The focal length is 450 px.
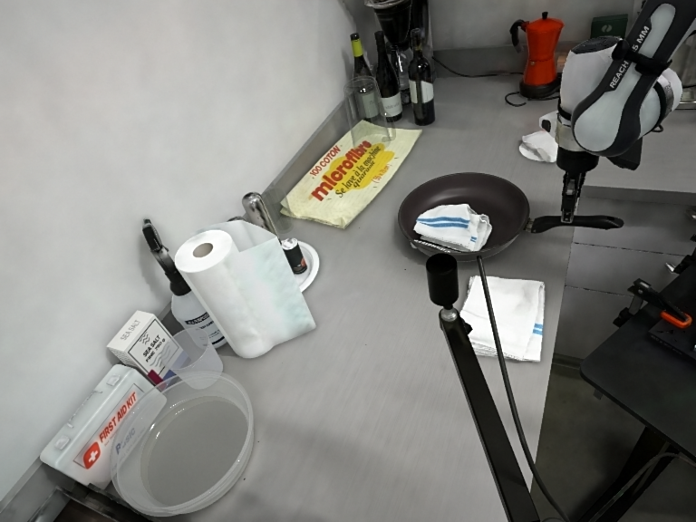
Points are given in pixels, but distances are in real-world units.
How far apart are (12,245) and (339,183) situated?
34.19 inches

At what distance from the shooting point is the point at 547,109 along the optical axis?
4.729ft

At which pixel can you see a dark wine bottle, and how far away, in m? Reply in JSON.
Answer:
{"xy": [419, 72], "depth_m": 1.405}

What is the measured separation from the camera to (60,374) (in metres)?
0.827

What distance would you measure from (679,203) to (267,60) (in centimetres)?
110.4

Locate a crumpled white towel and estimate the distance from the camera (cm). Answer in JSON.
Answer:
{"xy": [464, 220], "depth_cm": 104.9}

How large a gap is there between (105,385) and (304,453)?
1.321 feet

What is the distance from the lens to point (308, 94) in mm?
1407

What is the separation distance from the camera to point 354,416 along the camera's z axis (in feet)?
2.759

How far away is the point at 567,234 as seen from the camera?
1046mm

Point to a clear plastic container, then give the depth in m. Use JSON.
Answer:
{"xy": [168, 454], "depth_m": 0.842}

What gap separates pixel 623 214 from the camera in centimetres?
119.9

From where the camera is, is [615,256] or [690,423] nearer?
[690,423]

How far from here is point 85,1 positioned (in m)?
0.767

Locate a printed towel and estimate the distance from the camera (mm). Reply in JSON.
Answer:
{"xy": [336, 202], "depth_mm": 1320}

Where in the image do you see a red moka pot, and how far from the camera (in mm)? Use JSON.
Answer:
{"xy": [543, 52], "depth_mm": 1400}

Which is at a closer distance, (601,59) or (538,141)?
(601,59)

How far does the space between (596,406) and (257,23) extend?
1.707 metres

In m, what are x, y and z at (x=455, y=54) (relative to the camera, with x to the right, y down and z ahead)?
(0.404, -0.776, 1.685)

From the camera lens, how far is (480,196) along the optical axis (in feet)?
3.928

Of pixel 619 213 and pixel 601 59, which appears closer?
pixel 601 59

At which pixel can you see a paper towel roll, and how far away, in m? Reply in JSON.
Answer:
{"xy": [227, 284], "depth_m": 0.842}

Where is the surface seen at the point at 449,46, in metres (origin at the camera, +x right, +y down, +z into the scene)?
(0.385, -0.810, 1.690)
